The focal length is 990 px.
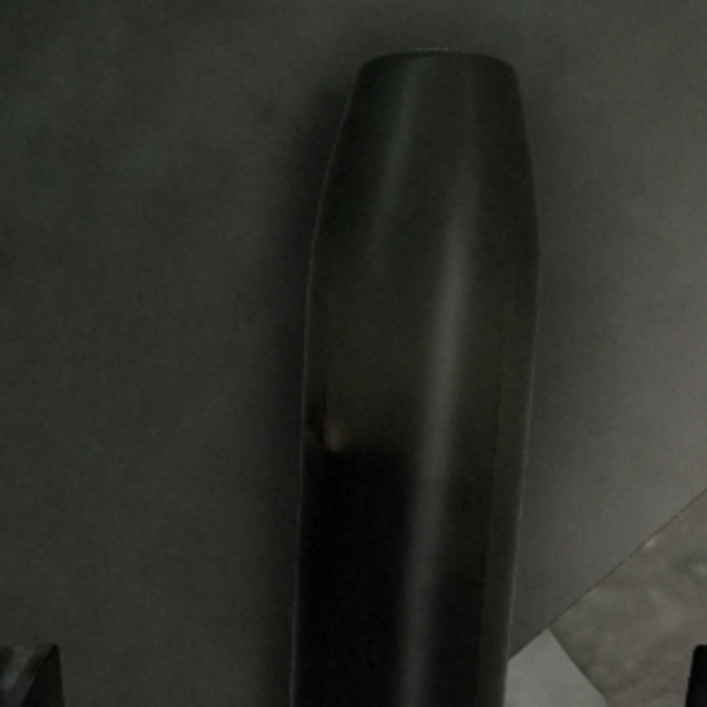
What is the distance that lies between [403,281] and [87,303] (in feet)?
0.246

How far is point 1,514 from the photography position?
20.3cm

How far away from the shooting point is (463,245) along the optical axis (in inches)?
5.99

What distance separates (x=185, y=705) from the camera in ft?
0.668

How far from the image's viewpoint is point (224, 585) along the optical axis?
0.200 m

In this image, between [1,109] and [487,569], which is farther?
[1,109]

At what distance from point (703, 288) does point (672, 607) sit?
1.056 meters

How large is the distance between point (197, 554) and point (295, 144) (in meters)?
0.082

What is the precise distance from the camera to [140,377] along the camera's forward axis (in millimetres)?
198

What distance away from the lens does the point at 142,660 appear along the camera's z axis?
0.668 feet

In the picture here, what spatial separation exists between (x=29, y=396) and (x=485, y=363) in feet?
0.320

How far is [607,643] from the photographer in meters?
1.157

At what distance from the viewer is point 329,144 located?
19.0 centimetres

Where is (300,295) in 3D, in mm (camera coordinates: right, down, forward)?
(-10, -10, 193)

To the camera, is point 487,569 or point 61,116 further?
point 61,116

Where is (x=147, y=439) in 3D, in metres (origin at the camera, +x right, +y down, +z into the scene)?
(-0.042, 0.018, 0.199)

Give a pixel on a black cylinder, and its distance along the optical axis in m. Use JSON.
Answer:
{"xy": [391, 228], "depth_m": 0.153}
